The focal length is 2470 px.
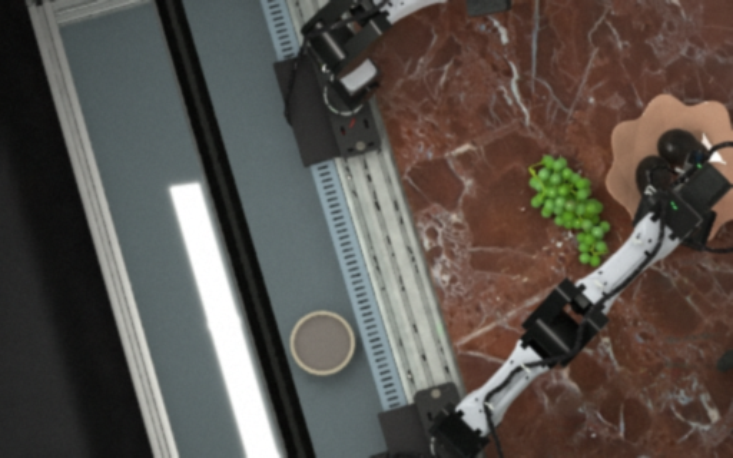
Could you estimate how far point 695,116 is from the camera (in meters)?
4.038

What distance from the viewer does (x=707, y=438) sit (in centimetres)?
397.1

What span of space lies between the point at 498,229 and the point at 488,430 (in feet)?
1.309

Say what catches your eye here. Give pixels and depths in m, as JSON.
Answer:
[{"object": "round disc", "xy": [317, 351], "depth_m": 3.974}]

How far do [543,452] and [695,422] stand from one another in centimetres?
25.1

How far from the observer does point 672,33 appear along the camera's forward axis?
411.0 centimetres

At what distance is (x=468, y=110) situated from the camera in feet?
13.371

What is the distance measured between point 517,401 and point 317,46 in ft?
2.313

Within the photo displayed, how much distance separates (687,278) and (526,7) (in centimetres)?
52.6

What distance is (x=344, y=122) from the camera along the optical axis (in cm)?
403.6

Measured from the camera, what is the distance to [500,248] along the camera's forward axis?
402.9 cm

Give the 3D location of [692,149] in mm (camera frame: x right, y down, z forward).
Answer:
(512, -125, 3876)

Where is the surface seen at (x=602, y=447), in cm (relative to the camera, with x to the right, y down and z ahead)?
(37.8, 35.1, 396.4)

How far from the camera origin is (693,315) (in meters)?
4.012

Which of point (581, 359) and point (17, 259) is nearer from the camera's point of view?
point (581, 359)

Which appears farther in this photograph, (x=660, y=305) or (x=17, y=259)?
(x=17, y=259)

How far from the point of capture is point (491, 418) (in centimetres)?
376.8

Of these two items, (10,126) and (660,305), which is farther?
(10,126)
